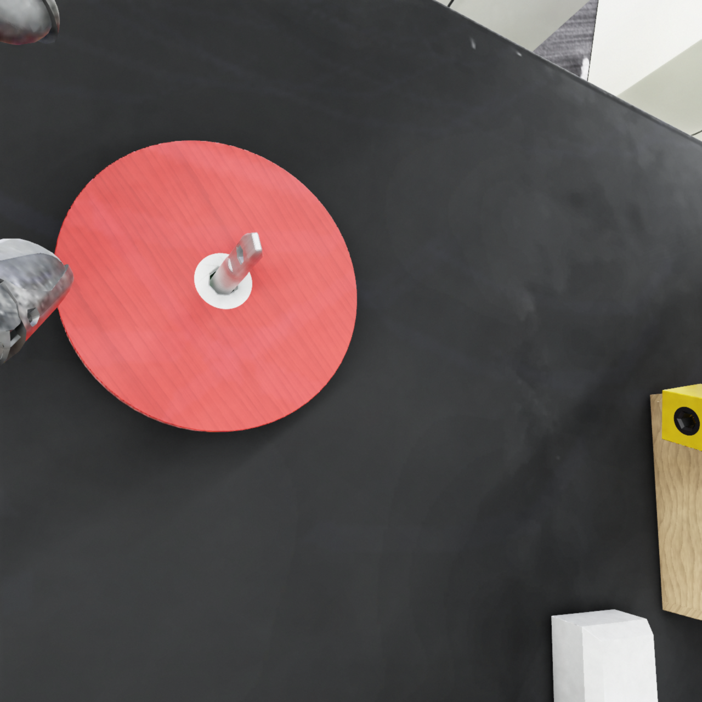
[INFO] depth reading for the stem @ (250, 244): 181 millimetres.
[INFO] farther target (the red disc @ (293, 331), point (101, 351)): The red disc @ (293, 331).
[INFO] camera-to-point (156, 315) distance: 208 millimetres.
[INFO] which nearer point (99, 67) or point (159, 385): Point (159, 385).
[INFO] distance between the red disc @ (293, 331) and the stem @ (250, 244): 59 millimetres.
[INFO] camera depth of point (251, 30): 304 millimetres.
